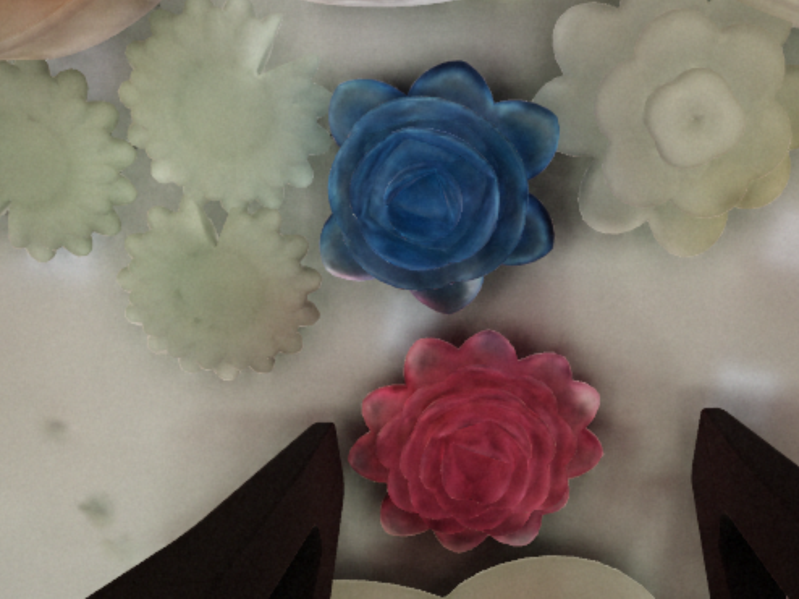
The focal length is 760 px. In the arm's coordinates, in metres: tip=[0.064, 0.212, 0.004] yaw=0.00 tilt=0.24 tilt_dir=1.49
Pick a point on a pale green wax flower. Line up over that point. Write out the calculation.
Pale green wax flower: at (201, 75)
Where the gripper would land: (514, 430)
Error right in the picture ≈ -0.041 m
Error up in the picture ≈ 0.054 m
Picture right, in the arm's axes = (cos(yaw), sin(yaw)) = (cos(0.00), sin(0.00)) = (1.000, 0.000)
Picture up, in the arm's axes = (-sin(yaw), cos(yaw)) = (0.000, 1.000)
Move = error right * picture right + error up * picture up = -0.041 * (1.000, 0.000) + 0.054 * (0.000, 1.000) = (-0.041, 0.054) m
Goal = tip + move = (0.064, 0.212) + (-0.041, 0.054) = (0.023, 0.266) m
Distance to move = sqrt((-0.041)^2 + 0.054^2) = 0.068 m
Already lined up (within 0.02 m)? 0.068 >= 0.02, so no
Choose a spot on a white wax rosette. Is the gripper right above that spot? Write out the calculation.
White wax rosette: at (655, 131)
Where the gripper would land: (514, 430)
Error right in the picture ≈ 0.017 m
Error up in the picture ≈ 0.047 m
Picture right, in the arm's axes = (cos(yaw), sin(yaw)) = (cos(0.00), sin(0.00)) = (1.000, 0.000)
Picture up, in the arm's axes = (-sin(yaw), cos(yaw)) = (0.000, 1.000)
Move = error right * picture right + error up * picture up = 0.017 * (1.000, 0.000) + 0.047 * (0.000, 1.000) = (0.017, 0.047) m
Goal = tip + move = (0.064, 0.212) + (0.017, 0.047) = (0.081, 0.259) m
Distance to move = sqrt(0.017^2 + 0.047^2) = 0.050 m
Lined up (within 0.02 m)? 0.050 >= 0.02, so no
